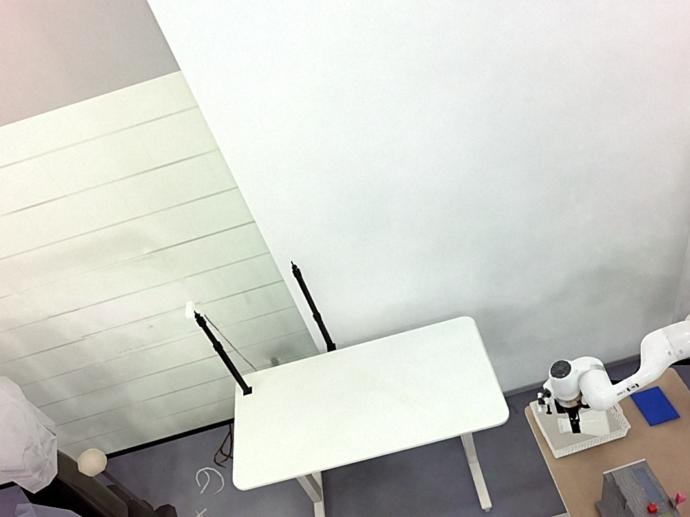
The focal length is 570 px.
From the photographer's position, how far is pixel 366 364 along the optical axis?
8.428ft

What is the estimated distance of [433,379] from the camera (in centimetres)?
242.4

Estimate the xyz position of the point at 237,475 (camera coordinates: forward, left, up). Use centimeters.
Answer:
(234.7, 43.7, -88.9)

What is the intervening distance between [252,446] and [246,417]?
15.5cm

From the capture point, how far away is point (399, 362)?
2.53 metres

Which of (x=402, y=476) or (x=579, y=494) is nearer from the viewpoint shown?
(x=579, y=494)

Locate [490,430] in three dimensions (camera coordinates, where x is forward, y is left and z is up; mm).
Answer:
(3153, -809, -956)

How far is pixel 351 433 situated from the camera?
2.34m

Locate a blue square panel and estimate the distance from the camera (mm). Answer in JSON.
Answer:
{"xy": [655, 400], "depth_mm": 2105}

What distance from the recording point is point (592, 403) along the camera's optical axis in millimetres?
1791

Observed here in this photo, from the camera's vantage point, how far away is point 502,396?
89.84 inches

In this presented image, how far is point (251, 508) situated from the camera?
126.08 inches

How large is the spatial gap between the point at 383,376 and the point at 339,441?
0.34 meters

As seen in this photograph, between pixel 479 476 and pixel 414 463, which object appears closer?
pixel 479 476

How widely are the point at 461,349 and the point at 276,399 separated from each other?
2.792 feet

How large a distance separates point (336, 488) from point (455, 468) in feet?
2.17

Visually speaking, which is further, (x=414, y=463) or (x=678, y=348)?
(x=414, y=463)

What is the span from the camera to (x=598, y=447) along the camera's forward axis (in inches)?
80.50
